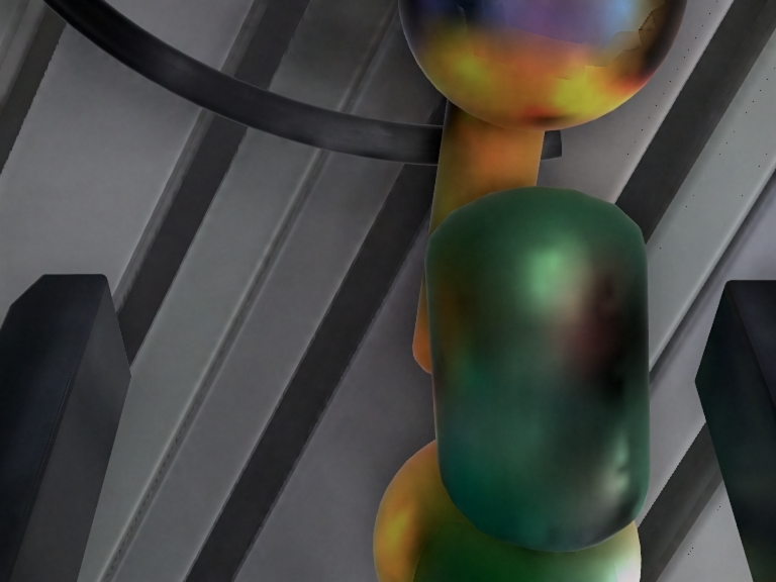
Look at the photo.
pixel (653,515) side-to-side offset relative to the gripper (cm; positive means right): 4.2
Euclidean distance to pixel (212,38) from fingertips (cm): 5.6
claw tip to pixel (510,239) distance (cm): 1.5
jaw tips to pixel (653,515) forward along the approach axis (cm): 1.7
